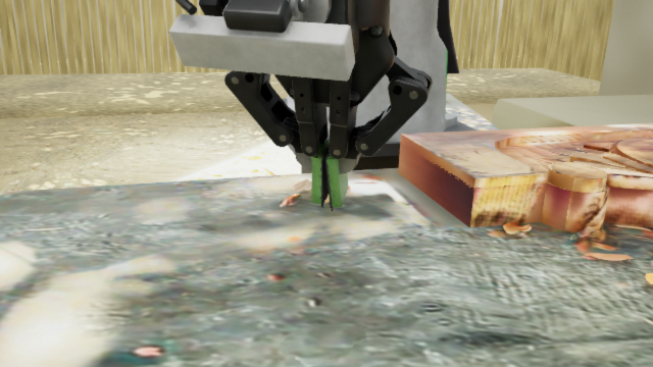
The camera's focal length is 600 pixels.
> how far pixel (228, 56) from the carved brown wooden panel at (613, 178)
Close to 0.277 m.
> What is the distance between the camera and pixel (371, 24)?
About 0.330 m from the camera.
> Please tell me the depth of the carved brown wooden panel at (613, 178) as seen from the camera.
That's 0.401 m.
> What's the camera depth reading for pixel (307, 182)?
About 0.463 m.
